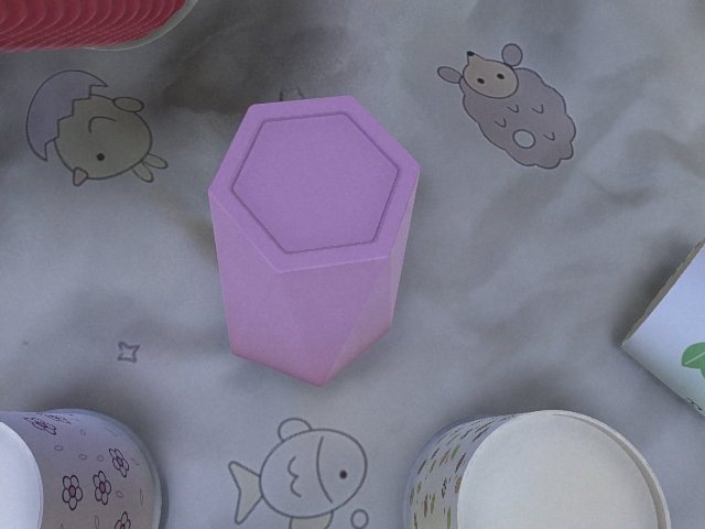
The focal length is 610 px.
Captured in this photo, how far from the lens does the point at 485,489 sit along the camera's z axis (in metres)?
0.161

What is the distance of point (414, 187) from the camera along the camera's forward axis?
0.159 m

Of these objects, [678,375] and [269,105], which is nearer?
[269,105]

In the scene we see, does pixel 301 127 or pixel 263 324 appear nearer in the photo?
pixel 301 127

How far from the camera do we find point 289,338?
189 millimetres

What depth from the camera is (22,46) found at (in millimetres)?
137

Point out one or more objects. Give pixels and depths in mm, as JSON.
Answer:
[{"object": "pink faceted plastic cup", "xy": [284, 261], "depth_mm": 145}]

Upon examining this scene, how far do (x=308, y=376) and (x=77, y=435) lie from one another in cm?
7.7

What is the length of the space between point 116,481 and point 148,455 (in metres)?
0.029

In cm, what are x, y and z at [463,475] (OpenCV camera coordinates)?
(2.8, 5.4, 15.8)

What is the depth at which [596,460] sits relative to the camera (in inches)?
6.45

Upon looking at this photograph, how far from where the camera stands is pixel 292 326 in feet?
0.580

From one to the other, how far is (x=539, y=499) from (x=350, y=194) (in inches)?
3.67

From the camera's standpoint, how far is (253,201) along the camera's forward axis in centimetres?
15.1

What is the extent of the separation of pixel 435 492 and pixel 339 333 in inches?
2.13

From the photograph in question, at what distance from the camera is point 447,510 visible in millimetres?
164

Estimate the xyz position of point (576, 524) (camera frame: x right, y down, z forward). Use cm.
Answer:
(5.8, 6.7, 15.8)

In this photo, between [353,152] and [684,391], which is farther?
[684,391]
